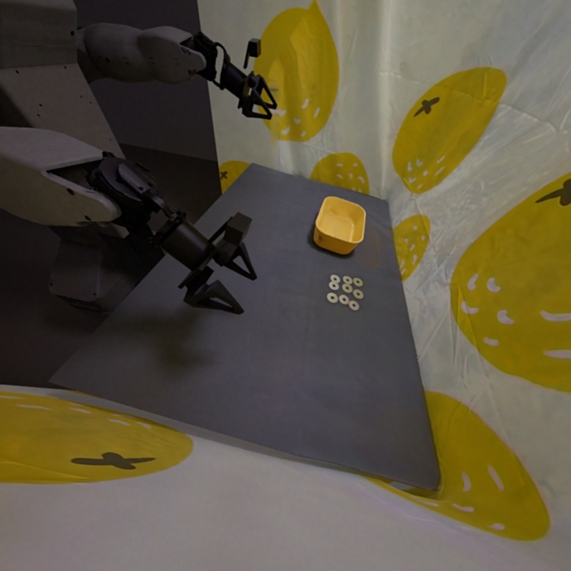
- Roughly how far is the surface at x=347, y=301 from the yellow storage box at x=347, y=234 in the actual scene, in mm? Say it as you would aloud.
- Three hundred nine millimetres.
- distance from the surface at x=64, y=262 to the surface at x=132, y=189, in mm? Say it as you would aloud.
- Nine hundred thirty-four millimetres.
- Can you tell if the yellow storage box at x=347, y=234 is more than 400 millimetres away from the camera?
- Yes.
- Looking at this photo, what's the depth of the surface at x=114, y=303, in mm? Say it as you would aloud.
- Eight hundred thirty-four millimetres.
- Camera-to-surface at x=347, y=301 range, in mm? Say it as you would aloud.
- Four hundred ninety-eight millimetres.
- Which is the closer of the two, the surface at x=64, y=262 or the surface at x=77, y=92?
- The surface at x=77, y=92.
